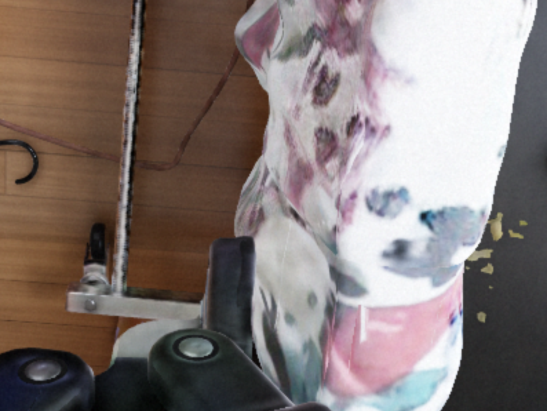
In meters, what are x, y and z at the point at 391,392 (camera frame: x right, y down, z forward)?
(0.032, 0.051, 0.263)

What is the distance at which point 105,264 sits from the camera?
1.108 meters

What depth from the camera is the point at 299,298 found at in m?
0.284

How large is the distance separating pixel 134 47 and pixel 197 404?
90.4 centimetres

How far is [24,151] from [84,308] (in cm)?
21.0

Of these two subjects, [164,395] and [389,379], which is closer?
[164,395]

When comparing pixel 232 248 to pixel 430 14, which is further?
pixel 430 14

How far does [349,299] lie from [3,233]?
0.983 m

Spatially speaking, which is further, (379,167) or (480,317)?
(480,317)

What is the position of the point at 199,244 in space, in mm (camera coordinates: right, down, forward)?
(-92, 49, 1190)

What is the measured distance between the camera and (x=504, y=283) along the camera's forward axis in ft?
2.365

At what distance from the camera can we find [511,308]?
0.728 metres

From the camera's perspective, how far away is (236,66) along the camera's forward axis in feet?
3.651

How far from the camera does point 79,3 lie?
42.46 inches

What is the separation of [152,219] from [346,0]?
0.944 m

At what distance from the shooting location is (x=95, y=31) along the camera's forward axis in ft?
3.577

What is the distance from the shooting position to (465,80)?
232 millimetres

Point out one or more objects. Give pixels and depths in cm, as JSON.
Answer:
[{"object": "clothes rack", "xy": [130, 304], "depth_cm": 107.3}]
